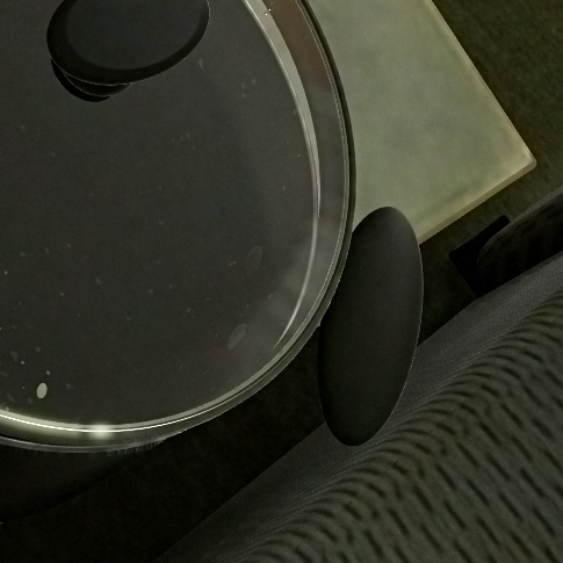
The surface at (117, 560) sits 1.2 metres from the camera.
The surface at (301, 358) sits 1.4 metres from the camera.
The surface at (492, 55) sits 1.6 metres from the camera.
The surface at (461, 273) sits 1.5 metres from the camera.
